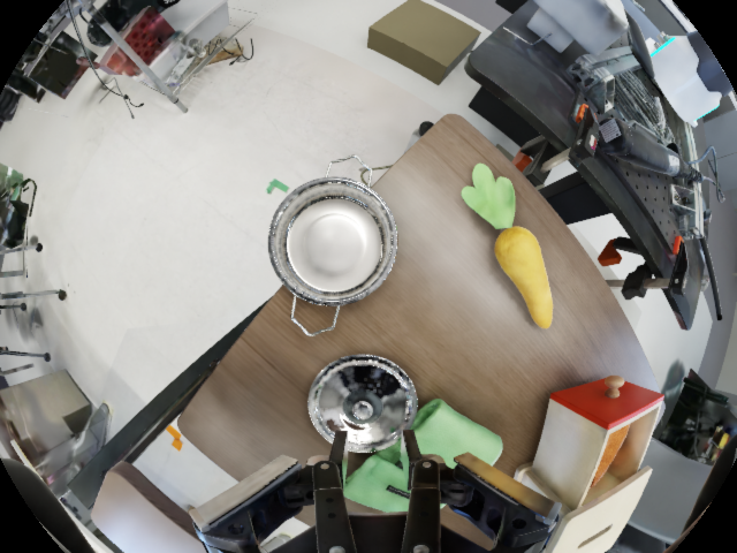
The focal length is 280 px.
* **spatial distance the steel pot lid at pixel (341, 399) to the carrot plushie at pixel (527, 264):** 0.20 m.
* **estimated 3D distance, point (302, 128) to point (61, 186):** 1.49 m.
* **more distant of point (302, 128) / the steel pot lid at pixel (341, 399):** Point (302, 128).
* **point (61, 186) range from camera:** 0.86 m.
